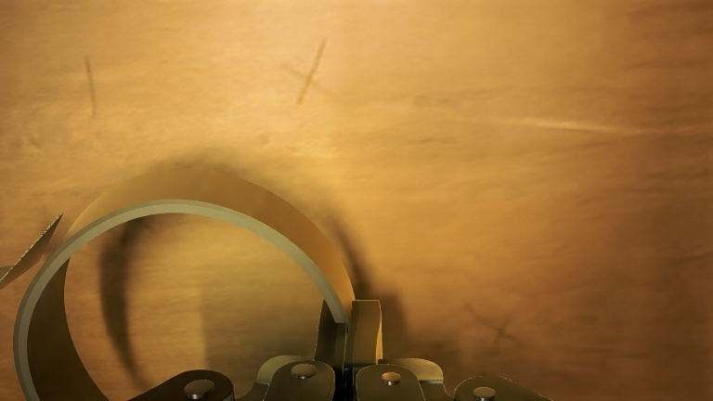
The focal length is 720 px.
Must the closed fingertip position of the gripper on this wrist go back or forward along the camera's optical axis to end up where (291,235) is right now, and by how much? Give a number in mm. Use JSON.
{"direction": "back", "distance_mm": 22}

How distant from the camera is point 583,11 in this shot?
0.605 ft

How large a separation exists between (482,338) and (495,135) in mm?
59

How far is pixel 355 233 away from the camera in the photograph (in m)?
0.205

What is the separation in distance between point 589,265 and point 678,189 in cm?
3.1

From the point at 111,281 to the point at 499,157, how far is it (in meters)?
0.119

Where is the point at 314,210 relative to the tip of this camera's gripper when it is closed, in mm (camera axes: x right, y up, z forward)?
(-10, 32, 19)

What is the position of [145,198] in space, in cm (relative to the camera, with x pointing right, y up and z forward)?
(-4.7, 0.1, 16.1)

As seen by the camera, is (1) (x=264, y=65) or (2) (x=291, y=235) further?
(1) (x=264, y=65)

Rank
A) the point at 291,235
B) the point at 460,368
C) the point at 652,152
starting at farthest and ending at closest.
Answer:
1. the point at 460,368
2. the point at 652,152
3. the point at 291,235

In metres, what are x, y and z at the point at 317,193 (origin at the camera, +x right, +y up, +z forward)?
(-0.011, 0.002, 0.203)

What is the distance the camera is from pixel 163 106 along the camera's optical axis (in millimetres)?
202

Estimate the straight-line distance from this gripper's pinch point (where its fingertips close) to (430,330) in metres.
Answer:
0.033

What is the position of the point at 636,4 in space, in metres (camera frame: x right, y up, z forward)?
(0.071, 0.050, 0.183)

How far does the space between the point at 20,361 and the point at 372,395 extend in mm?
90

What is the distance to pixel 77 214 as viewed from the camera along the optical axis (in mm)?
212

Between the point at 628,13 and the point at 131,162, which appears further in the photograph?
the point at 131,162

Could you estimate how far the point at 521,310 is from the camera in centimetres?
20.5

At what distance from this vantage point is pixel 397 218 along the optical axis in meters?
0.202

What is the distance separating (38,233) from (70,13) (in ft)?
0.214

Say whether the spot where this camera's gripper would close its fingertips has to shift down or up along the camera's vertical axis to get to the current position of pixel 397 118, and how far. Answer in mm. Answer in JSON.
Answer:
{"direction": "up", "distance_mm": 57}

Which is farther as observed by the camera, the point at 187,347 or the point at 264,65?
the point at 187,347

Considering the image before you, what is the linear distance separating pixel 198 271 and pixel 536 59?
4.42 inches

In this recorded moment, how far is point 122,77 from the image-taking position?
0.659 feet

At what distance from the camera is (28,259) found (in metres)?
0.174

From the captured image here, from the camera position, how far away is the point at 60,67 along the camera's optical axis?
202 millimetres

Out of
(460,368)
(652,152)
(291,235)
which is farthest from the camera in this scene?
(460,368)
